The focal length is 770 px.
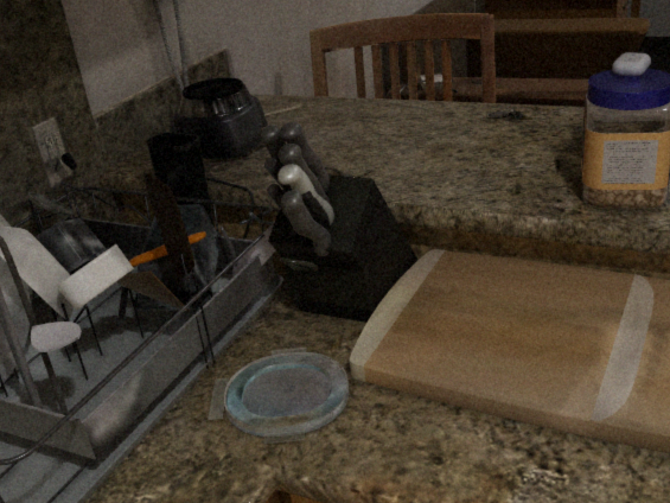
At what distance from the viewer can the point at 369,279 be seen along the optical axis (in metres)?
1.09

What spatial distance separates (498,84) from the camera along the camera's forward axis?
2508 mm

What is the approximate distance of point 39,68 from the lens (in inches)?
51.26

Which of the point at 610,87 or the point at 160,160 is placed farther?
the point at 160,160

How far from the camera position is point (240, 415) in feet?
3.20

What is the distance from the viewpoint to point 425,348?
1.03 m

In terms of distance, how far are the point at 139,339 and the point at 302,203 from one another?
37.1cm

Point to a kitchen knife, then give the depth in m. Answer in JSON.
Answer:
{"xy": [289, 205], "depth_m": 0.946}

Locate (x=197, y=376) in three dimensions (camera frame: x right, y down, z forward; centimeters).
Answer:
(-18.8, 17.1, 105.8)

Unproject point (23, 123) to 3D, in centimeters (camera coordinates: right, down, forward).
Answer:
(-52.0, -21.3, 128.5)

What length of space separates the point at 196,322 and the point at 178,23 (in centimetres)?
80.3

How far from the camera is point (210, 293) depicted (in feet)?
3.68

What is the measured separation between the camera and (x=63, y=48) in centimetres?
134.4

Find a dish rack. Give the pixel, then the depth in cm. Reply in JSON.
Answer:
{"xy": [76, 402], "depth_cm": 104.4}

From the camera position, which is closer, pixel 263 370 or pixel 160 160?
pixel 263 370

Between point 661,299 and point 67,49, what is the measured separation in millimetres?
1048

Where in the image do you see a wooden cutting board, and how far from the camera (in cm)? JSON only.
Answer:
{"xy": [448, 306], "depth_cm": 110.9}

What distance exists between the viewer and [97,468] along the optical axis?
0.93 m

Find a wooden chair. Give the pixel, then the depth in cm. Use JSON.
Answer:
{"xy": [416, 25], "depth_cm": 197.7}

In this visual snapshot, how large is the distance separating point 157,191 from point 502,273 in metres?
0.53
